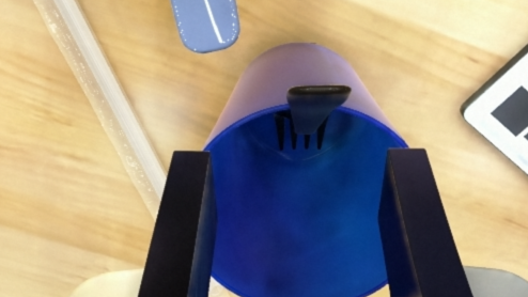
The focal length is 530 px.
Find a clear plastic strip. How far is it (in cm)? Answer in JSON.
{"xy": [98, 77], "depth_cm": 25.1}
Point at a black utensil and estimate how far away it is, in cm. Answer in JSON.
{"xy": [300, 99], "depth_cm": 11.6}
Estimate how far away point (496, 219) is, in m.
0.29
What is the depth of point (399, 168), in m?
0.10
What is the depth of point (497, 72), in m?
0.26
